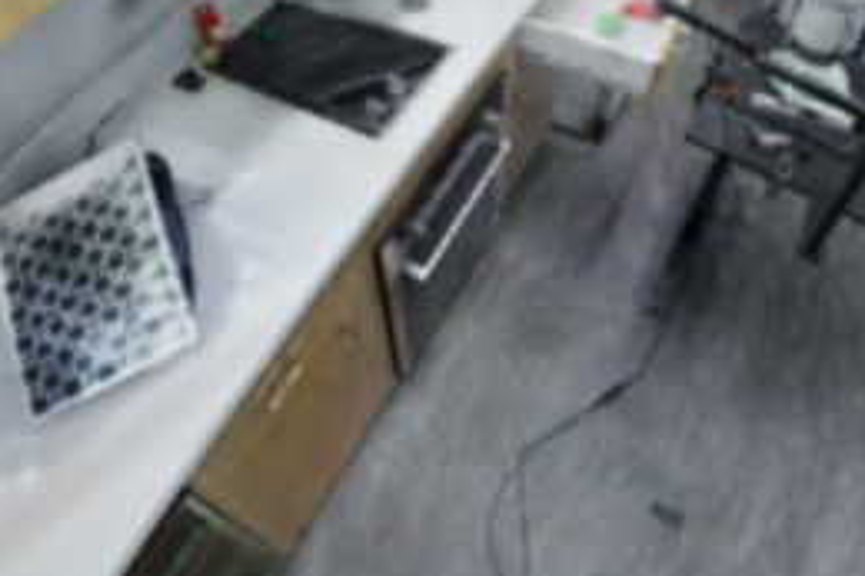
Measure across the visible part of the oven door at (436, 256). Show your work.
Physical size ≈ 55.5 cm
Edges: (387, 338), (506, 140)
Size in the image = √((506 - 387)² + (338 - 140)²) = 231 px
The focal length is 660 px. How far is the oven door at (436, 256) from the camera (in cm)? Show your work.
Distance from the camera = focal length × physical size / size in the image = 660 × 55.5 / 231 = 158.6 cm
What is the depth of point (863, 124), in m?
0.965
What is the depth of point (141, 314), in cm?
91.5
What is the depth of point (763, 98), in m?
1.476
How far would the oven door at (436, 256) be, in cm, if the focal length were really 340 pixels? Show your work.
Distance from the camera = focal length × physical size / size in the image = 340 × 55.5 / 231 = 81.7 cm
